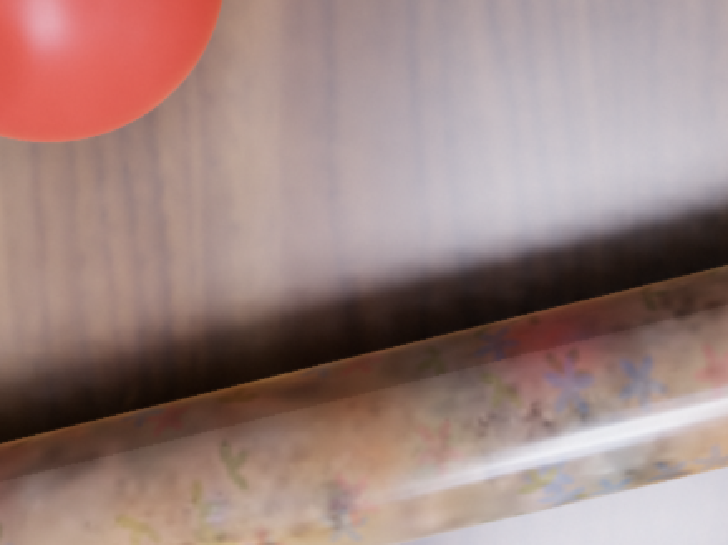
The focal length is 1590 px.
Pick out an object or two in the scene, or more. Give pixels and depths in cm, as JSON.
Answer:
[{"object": "wrapping paper roll", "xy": [531, 433], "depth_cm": 29.3}]

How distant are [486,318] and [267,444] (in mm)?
56

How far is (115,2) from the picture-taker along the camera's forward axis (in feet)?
0.827

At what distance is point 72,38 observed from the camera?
252mm

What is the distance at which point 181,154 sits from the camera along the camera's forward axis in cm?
31.9

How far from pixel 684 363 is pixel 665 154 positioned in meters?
0.047

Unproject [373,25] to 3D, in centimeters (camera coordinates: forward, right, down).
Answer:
(30.9, 0.2, -4.8)

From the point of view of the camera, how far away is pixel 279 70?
0.313 meters

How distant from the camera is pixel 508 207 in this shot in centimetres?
31.9

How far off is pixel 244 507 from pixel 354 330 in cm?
4.8

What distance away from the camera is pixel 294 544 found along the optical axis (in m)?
0.303

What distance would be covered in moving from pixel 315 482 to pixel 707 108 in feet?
0.348

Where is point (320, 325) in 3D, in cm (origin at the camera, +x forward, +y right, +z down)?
(32.9, -0.9, 1.1)

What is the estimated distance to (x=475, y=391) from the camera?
0.971ft

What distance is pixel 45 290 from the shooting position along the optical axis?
1.078ft
